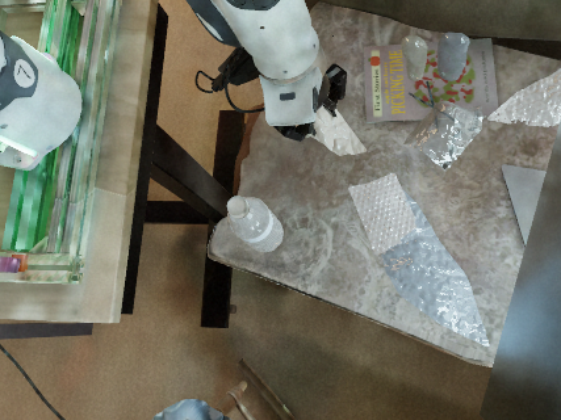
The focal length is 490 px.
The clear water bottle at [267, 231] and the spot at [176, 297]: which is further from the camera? Looks like the spot at [176, 297].
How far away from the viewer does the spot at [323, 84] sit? Roughly 680 millimeters.
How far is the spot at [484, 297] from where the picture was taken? Somewhere near 768 millimeters.
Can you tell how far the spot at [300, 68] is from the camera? Around 600 millimeters.
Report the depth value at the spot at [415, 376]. I'd say 1288 millimeters.
